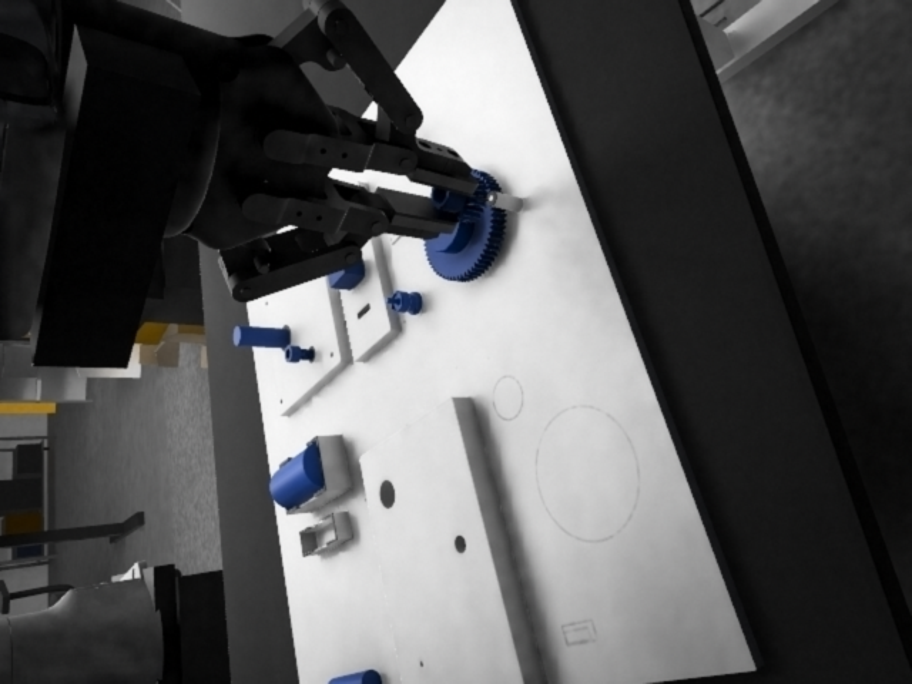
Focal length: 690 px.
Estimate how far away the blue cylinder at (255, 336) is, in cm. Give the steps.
Physical size ≈ 4.2 cm
Opposite edges: (234, 335), (289, 339)
Size in pixels = √((289 - 234)² + (339 - 335)²) = 55 px
Distance from the camera = focal length · physical size / size in pixels = 690 · 4.2 / 55 = 52.7 cm
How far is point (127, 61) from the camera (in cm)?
16.3
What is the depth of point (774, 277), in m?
0.257
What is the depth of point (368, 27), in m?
0.504
